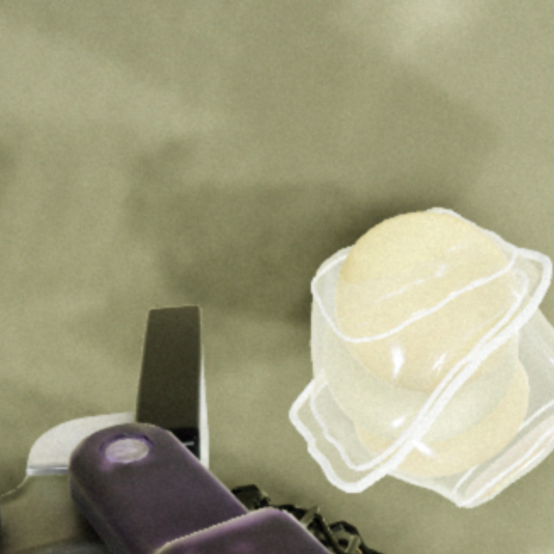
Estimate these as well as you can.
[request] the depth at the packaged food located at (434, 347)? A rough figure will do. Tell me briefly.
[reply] The camera is 15 centimeters from the packaged food located at (434, 347).
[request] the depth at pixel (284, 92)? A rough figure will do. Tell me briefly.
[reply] The camera is 16 centimeters from pixel (284, 92).
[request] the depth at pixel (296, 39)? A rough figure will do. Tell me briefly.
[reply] The camera is 16 centimeters from pixel (296, 39).
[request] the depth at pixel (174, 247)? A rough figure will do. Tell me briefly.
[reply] The camera is 18 centimeters from pixel (174, 247).
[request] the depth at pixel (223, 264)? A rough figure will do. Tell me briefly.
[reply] The camera is 18 centimeters from pixel (223, 264).
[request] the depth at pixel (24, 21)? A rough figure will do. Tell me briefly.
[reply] The camera is 16 centimeters from pixel (24, 21).
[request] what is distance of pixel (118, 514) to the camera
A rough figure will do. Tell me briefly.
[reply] 11 centimeters.
